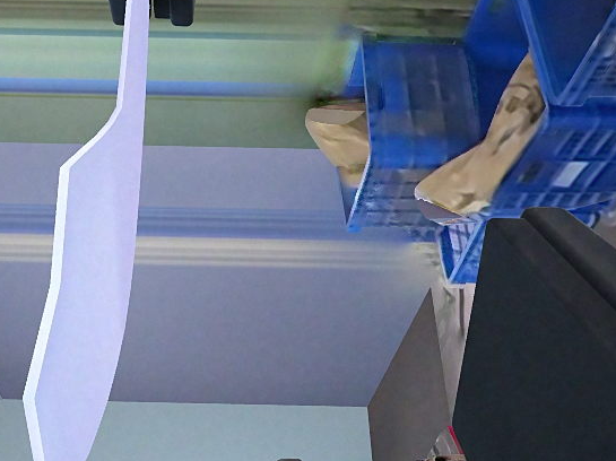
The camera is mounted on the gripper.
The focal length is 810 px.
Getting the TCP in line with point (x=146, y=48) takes 1.2 cm to the left and 1.2 cm up.
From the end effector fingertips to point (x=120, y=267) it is 3.3 cm.
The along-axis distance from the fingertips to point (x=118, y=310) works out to 2.6 cm.
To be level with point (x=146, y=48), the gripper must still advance 7.9 cm.
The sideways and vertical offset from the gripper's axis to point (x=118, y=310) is 1.2 cm to the left and 1.3 cm down.
